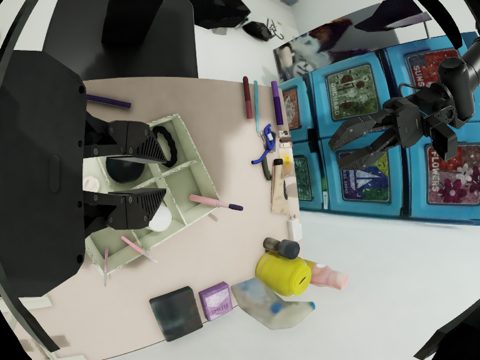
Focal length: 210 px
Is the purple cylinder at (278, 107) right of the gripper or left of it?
Right
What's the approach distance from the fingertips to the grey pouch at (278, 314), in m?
About 0.144 metres
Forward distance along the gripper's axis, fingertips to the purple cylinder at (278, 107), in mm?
About 303 millimetres
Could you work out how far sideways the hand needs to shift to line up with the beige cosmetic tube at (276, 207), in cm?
Right: 17.1 centimetres
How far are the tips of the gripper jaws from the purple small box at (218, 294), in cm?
About 30.5 centimetres
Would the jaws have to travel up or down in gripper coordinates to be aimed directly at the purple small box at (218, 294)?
Down
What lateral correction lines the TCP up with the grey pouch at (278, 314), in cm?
Right: 16.1 centimetres
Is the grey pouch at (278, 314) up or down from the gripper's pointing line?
Down
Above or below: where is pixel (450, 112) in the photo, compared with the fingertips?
Above
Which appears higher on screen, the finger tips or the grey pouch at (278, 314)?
The finger tips
